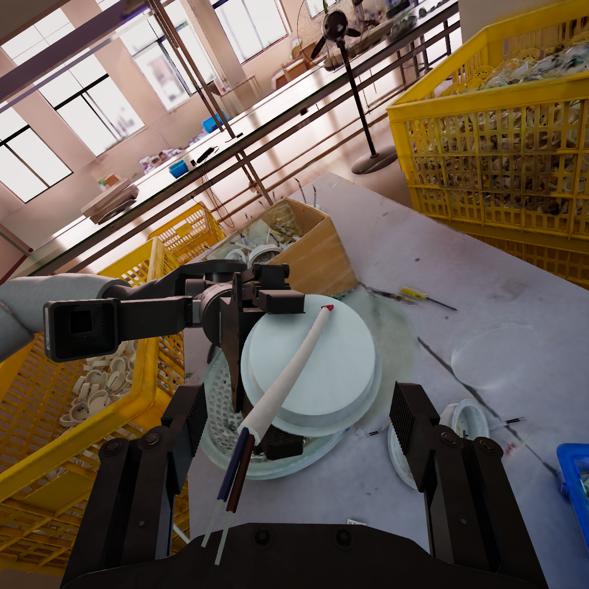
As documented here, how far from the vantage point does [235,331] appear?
193 millimetres

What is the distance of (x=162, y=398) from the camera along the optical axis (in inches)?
25.39

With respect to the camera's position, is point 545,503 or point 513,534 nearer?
point 513,534

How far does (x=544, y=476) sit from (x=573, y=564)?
2.52 inches

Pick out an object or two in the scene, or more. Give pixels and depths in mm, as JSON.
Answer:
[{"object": "white lamp housing", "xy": [301, 354], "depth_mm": 105}, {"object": "yellow crate", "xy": [154, 396], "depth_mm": 621}]

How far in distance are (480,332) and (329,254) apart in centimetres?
25.2

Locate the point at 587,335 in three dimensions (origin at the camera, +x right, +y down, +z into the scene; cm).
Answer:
(34.0, 4.7, 36.2)

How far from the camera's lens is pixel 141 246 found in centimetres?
122.0

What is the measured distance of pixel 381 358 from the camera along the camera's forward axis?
0.466 metres

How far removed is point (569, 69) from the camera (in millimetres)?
840

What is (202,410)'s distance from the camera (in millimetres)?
113

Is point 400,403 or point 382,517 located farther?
point 382,517

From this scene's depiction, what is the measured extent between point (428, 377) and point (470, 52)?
1354 millimetres

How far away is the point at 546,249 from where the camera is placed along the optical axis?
3.259ft

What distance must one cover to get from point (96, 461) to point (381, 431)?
0.612 meters

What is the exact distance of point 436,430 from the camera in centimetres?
9.3

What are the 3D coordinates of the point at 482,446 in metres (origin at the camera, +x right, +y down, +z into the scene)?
(0.053, 0.043, 0.088)

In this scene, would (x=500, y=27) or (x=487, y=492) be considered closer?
(x=487, y=492)
